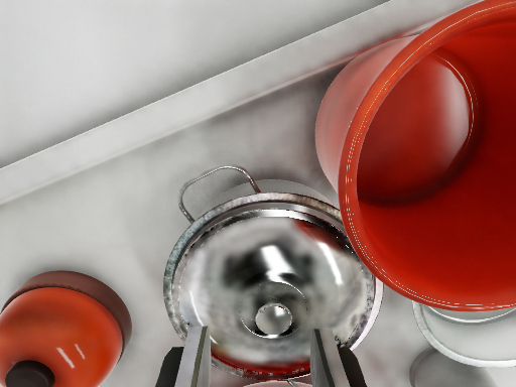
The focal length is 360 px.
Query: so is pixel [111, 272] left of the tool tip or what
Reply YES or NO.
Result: YES
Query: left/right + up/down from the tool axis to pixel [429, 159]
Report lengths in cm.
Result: right by 8.4, up by 5.1
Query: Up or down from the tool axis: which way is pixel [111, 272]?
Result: down
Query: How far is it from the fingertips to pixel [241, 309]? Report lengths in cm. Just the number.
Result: 2.7
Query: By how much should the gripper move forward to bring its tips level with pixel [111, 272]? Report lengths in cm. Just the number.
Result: 7.1
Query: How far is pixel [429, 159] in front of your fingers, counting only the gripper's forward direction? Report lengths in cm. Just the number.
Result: 6.9
